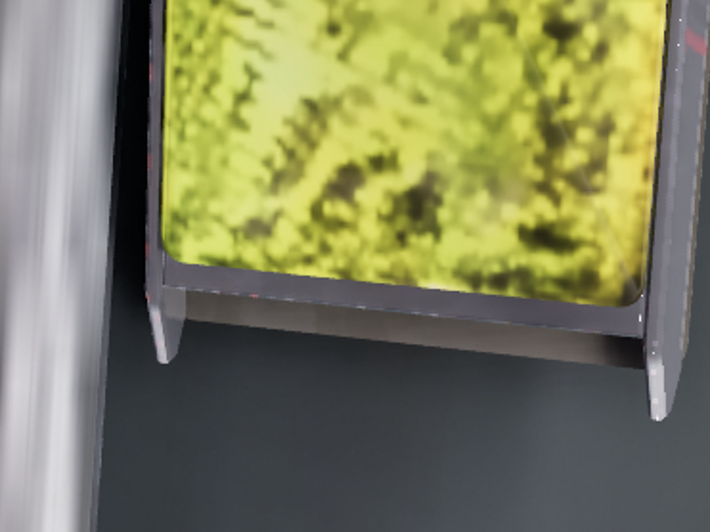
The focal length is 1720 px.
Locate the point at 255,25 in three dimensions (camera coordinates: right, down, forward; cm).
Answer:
(-1.0, -2.4, 17.4)

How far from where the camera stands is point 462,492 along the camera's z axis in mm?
210

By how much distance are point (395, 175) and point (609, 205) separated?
2.2 cm

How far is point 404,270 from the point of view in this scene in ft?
0.57

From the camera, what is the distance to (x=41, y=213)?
0.19 metres

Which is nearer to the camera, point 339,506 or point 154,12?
point 154,12

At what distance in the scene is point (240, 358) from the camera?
0.20 metres

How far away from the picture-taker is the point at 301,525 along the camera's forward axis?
208mm

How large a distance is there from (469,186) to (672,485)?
0.199 ft

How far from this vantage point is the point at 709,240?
0.674 feet

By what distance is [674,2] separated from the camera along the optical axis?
16.3cm

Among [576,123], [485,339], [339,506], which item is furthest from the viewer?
[339,506]

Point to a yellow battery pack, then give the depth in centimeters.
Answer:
[404,73], 17.1 centimeters

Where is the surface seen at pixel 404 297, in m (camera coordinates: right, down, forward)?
(0.005, 0.003, 0.176)

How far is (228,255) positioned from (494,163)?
0.03 metres

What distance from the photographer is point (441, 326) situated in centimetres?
18.9

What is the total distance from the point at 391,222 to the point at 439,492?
4.8 cm

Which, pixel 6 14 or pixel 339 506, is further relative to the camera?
pixel 339 506
